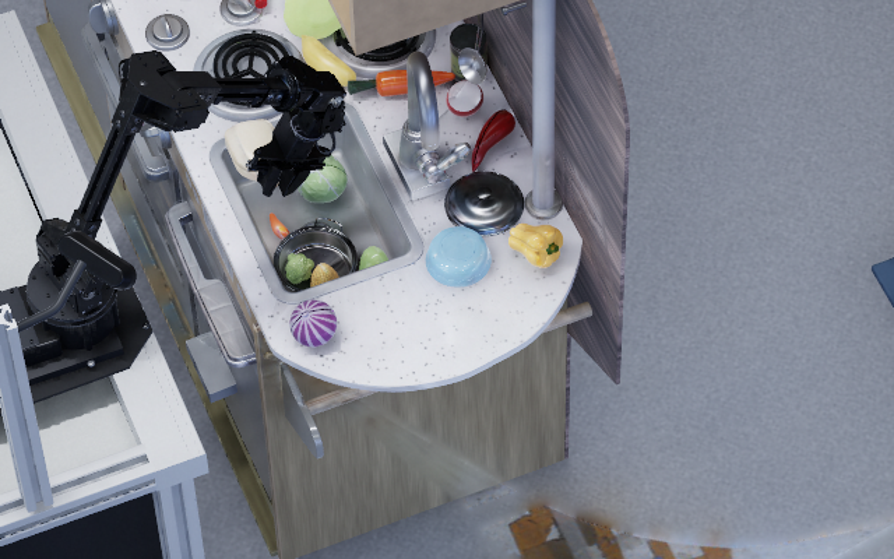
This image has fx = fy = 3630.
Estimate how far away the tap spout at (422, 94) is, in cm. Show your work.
Physical size ≈ 11.0 cm
Edge pixels: (421, 51), (424, 147)
Size in the image = √((424 - 421)² + (147 - 51)²) = 96 px
Distance = focal length · physical size / size in the image = 3630 · 11.0 / 96 = 415.9 cm
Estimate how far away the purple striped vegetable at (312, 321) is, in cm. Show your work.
Physical size ≈ 5.4 cm
Edge pixels: (312, 299), (312, 346)
Size in the image = 346 - 299 = 47 px
Distance = focal length · physical size / size in the image = 3630 · 5.4 / 47 = 417.1 cm
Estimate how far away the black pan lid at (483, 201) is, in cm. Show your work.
Physical size ≈ 9.5 cm
Edge pixels: (448, 189), (520, 215)
Size in the image = √((520 - 448)² + (215 - 189)²) = 77 px
Distance = focal length · physical size / size in the image = 3630 · 9.5 / 77 = 447.9 cm
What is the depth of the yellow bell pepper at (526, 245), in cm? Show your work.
Physical size ≈ 6.3 cm
Edge pixels: (508, 244), (560, 247)
Size in the image = √((560 - 508)² + (247 - 244)²) = 52 px
Distance = focal length · physical size / size in the image = 3630 · 6.3 / 52 = 439.8 cm
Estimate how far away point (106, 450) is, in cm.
413.6
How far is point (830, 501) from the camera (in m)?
4.72
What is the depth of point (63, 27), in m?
5.04
